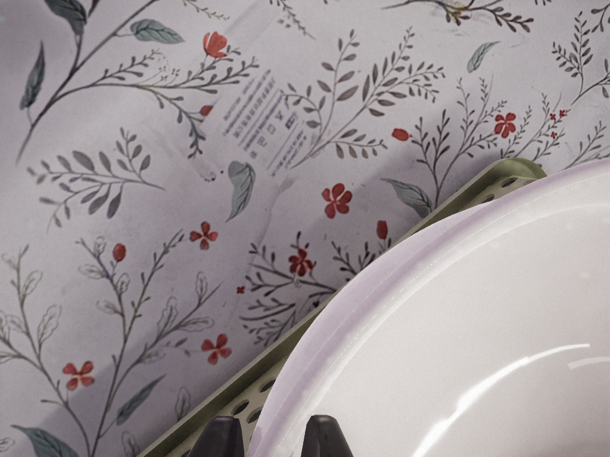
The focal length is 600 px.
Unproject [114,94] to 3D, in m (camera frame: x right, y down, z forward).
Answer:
(-0.084, -0.060, 0.268)

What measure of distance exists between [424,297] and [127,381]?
0.664ft

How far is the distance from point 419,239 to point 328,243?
22.0 centimetres

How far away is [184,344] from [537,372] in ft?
0.622

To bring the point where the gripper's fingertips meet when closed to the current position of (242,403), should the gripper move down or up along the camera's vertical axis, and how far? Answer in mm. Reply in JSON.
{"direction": "down", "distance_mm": 47}

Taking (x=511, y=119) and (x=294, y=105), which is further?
(x=511, y=119)

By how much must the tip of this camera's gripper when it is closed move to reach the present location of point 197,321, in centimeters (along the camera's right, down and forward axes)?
(-4.5, 0.8, 18.5)

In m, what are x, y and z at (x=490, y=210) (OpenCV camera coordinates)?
(0.020, -0.002, 0.067)

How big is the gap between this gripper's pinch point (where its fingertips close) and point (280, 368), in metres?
0.191

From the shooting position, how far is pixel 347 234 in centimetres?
30.7

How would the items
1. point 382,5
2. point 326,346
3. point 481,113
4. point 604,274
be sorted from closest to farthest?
point 326,346 < point 604,274 < point 382,5 < point 481,113

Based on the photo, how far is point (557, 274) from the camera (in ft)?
0.390

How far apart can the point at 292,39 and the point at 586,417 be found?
0.217 m

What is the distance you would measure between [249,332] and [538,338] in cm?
18.6

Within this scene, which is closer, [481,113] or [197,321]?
[197,321]

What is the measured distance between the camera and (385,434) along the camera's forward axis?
0.408ft

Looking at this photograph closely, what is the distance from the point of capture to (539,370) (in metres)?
0.131

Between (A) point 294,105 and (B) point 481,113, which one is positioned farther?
(B) point 481,113

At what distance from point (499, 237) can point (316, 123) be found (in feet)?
0.657

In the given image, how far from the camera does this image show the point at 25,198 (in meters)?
0.260

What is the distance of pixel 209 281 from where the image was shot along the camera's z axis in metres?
0.287

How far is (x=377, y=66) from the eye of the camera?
0.305m

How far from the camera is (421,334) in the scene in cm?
12.1

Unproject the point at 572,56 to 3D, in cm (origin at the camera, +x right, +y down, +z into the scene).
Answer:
(15.0, -9.7, 34.0)

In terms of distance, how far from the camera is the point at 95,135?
0.267 m

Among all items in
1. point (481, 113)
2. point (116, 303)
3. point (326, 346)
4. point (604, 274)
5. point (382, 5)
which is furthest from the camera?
point (481, 113)

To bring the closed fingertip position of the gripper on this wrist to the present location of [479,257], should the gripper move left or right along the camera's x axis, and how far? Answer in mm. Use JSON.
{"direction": "right", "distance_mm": 38}
